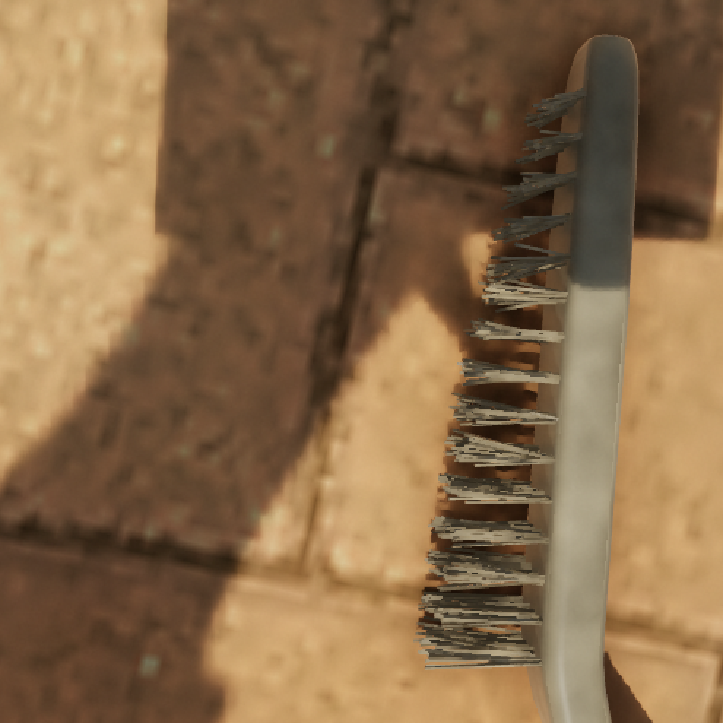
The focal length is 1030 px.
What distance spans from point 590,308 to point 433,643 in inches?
3.21

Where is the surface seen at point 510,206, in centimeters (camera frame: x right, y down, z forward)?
(3.5, -3.6, 24.0)

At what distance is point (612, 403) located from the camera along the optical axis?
22.0 cm

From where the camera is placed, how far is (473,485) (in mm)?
227

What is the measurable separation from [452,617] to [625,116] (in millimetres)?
114

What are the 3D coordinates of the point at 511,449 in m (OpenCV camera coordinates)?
(0.032, 0.019, 0.221)

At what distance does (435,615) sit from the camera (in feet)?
0.726

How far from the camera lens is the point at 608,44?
22.2 centimetres

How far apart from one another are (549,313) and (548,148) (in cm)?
3.7

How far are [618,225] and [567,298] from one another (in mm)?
19

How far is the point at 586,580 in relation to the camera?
8.68 inches

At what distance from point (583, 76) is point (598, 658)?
0.126 metres

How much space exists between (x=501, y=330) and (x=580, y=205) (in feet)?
0.105

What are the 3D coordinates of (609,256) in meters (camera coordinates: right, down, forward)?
(0.053, -0.023, 0.219)

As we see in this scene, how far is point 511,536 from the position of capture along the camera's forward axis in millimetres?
222

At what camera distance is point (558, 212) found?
23.4 cm

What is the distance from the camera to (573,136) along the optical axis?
0.727ft

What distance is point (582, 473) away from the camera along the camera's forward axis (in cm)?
22.0
